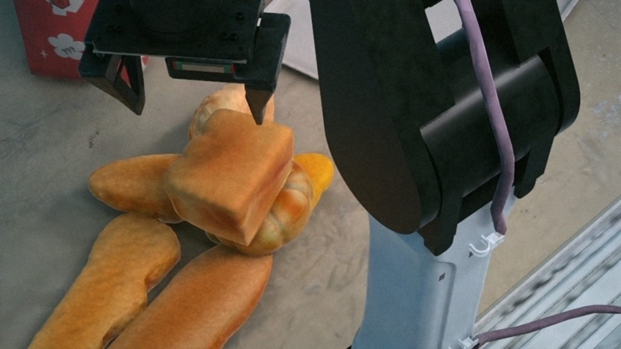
- How much distance separates the camera from the square bread loaf at <207, 178> in cm? Roughly is fine. Reply in plain English.
- About 76 cm from the camera.
- How much distance separates the camera from the round ribbed bread at <292, 202> in cm? Roughly is fine. Reply in plain English.
- About 81 cm from the camera.
- How much distance separates the camera from the spot at <157, 73> in cm? Roughly is fine. Reply in plain English.
- About 101 cm from the camera.
- How much distance separates the camera from the spot at <188, 162> in cm? Roughly is fine. Reply in plain English.
- About 78 cm from the camera.
